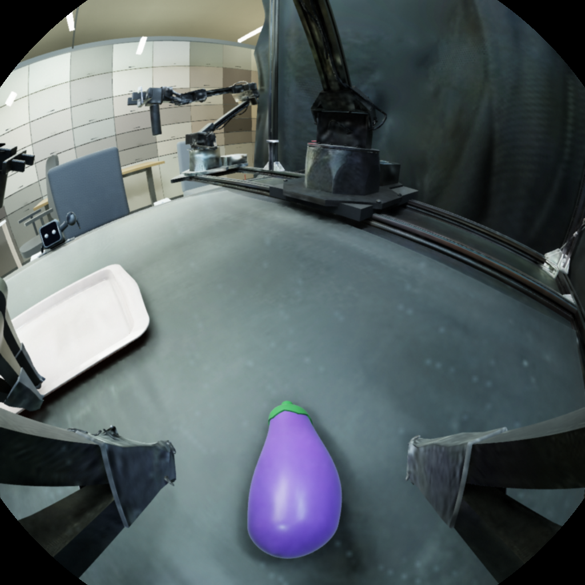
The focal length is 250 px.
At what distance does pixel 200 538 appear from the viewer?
64 millimetres

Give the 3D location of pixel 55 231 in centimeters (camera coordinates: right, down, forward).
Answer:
(-44.7, -11.5, 30.0)

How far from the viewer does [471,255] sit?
0.255 metres

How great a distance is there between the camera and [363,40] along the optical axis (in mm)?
373

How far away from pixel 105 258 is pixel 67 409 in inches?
9.19

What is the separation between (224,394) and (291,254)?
17.3cm

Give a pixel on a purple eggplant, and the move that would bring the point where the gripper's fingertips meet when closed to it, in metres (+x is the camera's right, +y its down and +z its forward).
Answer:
(301,523), offset (0.003, 0.019, -0.009)

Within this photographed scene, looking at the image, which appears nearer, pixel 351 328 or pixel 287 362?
pixel 287 362

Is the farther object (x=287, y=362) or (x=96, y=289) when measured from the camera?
(x=96, y=289)

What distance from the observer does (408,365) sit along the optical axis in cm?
14.7

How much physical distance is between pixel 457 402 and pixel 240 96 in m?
0.977

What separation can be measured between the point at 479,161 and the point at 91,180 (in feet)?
5.043

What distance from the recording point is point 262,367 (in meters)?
0.148

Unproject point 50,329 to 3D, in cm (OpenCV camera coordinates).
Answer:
(-23.3, 3.6, 15.3)

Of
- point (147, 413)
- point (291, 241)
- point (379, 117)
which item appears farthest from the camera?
point (379, 117)

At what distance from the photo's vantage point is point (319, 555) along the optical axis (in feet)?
0.200

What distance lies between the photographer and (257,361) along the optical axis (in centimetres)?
15.1

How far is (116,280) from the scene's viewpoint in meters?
0.202
